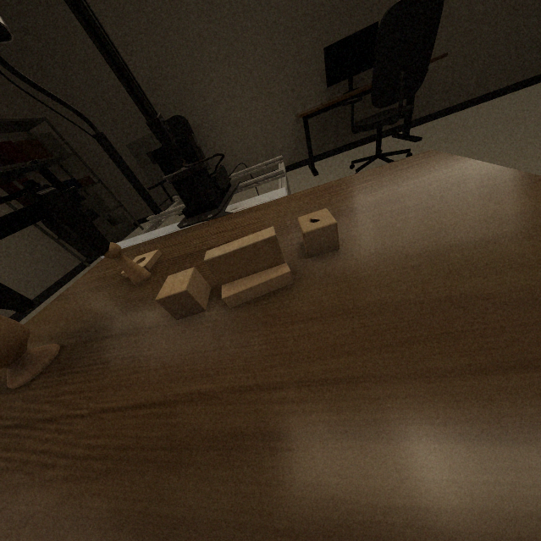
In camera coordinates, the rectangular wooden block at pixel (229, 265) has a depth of 5.7 inches.
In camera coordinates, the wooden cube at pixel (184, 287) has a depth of 5.7 inches.
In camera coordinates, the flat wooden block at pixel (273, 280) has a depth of 5.7 inches.
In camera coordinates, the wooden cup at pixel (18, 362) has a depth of 6.6 inches.
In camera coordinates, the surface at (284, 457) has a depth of 3.0 inches.
